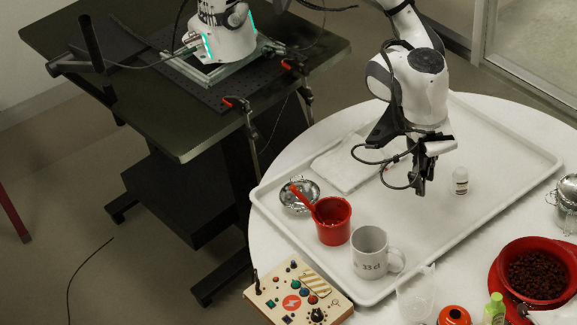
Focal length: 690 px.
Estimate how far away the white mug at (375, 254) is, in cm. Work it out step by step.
Real size ≈ 11.9 cm
Edge pixels: (365, 225), (383, 276)
Size in pixels = √((383 − 365)² + (276 − 225)²) = 54 px
Distance = focal length × real size / size in pixels = 690 × 11.9 / 54 = 152.1 cm
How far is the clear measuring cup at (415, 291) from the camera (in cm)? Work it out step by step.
Real size ≈ 10.6 cm
Edge pixels: (413, 267), (419, 320)
Size in pixels = √((419 − 413)² + (320 − 267)²) = 53 px
Distance = focal length × real size / size in pixels = 690 × 10.6 / 53 = 138.0 cm
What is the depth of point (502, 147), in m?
1.743
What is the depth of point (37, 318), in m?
2.450
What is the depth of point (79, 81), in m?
1.691
